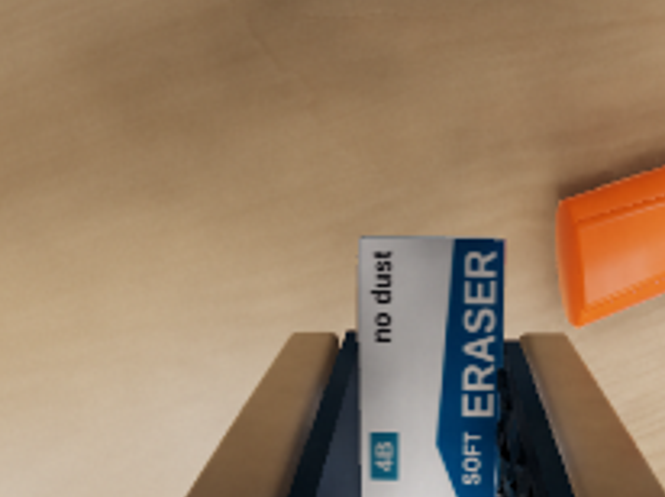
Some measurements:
(1) Which object, pixel (489, 240) or pixel (111, 201), has more distance to the camera? Answer in a sentence.
Solution: Of the two, pixel (489, 240) and pixel (111, 201), the farther is pixel (111, 201).
(2) Tell me the distance between pixel (372, 427) and pixel (111, 201). I need it in millimetres. Answer in a sentence.
Solution: The real-world distance between pixel (372, 427) and pixel (111, 201) is approximately 87 mm.
(3) Which sits closer to the camera, pixel (85, 75) or pixel (472, 446), in this frame? Answer in a sentence.
Solution: From the camera's viewpoint, the closer of pixel (85, 75) and pixel (472, 446) is pixel (472, 446).
(4) What distance is pixel (372, 427) from the camera at? I need it in millimetres. Answer in a sentence.
Solution: The image puts pixel (372, 427) at a depth of 87 mm.
(5) What's the camera's distance to pixel (595, 388)? I need it in millimetres. Answer in a sentence.
Solution: The z-distance from the camera to pixel (595, 388) is 71 mm.
(6) Pixel (563, 243) is how far from the camera? I need it in millimetres. Answer in a sentence.
Solution: From where the picture was taken, pixel (563, 243) is about 149 mm away.
(7) How far are pixel (472, 446) and pixel (489, 240) from each other? I need it in millimetres. Answer in a sentence.
Solution: In the real scene, pixel (472, 446) and pixel (489, 240) are separated by 24 mm, point to point.
